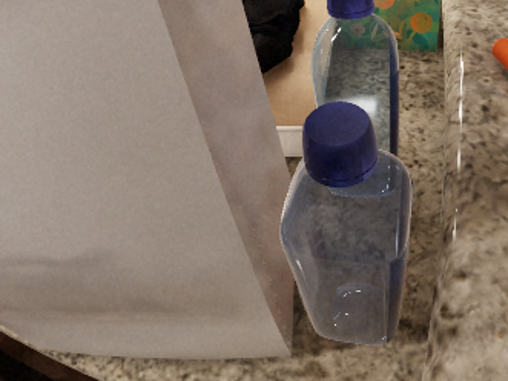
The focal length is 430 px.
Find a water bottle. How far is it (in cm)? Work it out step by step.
Location: (364, 274)
Endpoints: (280, 237), (408, 250)
Apparent size = sqrt((408 - 280)^2 + (250 - 237)^2) = 129 px
Actual size ≈ 5.8 cm
Distance from the camera = focal length * actual size / apparent size = 430 * 5.8 / 129 = 19.3 cm
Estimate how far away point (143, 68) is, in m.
0.120
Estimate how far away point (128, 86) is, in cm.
12.5
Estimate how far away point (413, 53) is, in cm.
48.6
